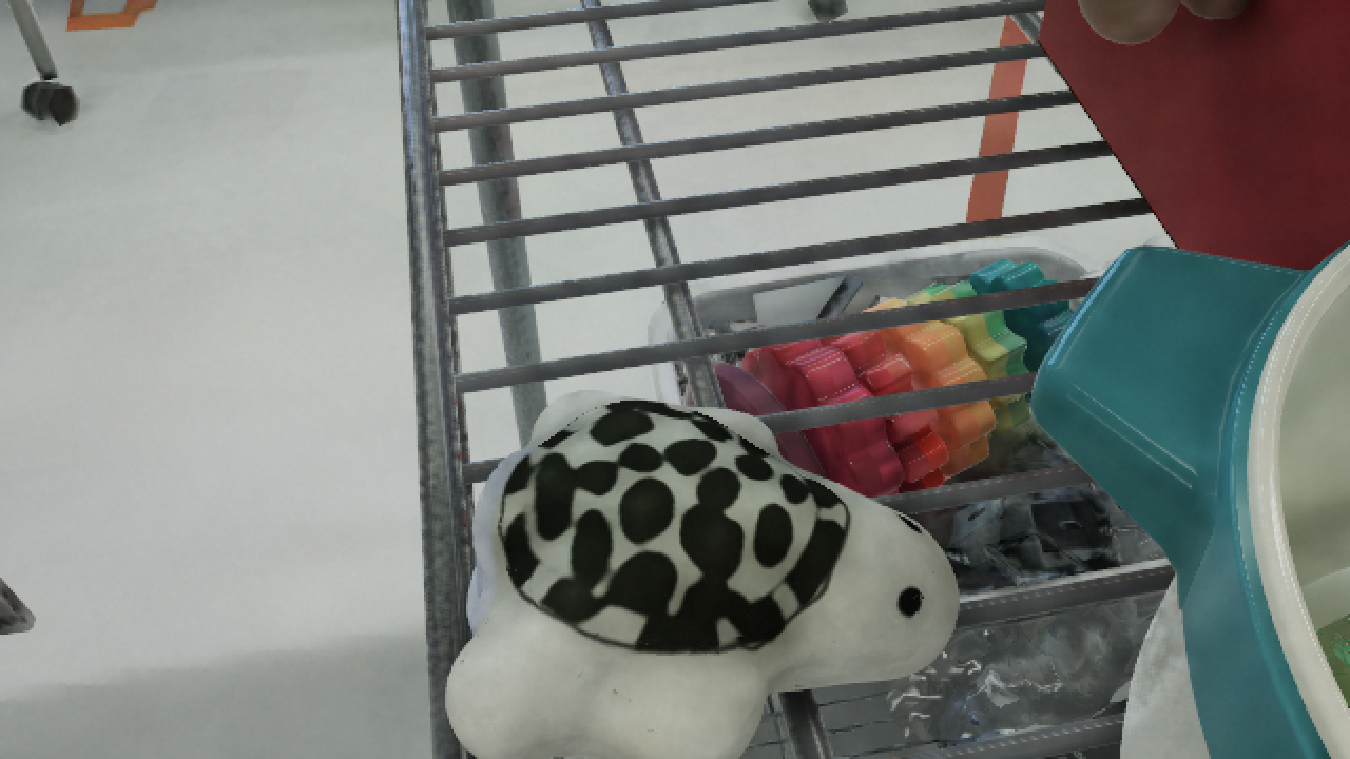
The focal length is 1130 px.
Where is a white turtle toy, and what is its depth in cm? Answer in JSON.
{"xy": [591, 601], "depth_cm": 12.9}
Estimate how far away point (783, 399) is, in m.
0.696
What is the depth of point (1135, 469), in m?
0.106
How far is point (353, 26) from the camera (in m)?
1.697
